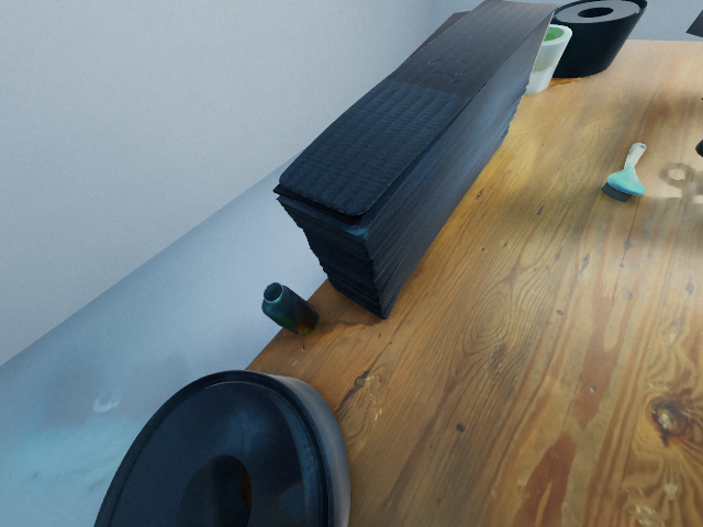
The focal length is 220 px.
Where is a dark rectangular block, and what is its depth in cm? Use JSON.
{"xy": [297, 197], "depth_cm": 17.8}
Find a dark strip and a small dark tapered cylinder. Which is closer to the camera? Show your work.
Dark strip: at (357, 146), depth ≈ 18.5 cm
Small dark tapered cylinder: at (289, 312), depth ≈ 25.6 cm
Compare the depths: 18.5 < 25.6
Answer: dark strip
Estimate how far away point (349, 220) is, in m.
0.157
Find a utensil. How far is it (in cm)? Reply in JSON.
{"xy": [623, 181], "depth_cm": 31.7}
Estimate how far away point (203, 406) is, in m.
0.205
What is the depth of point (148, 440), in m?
0.196
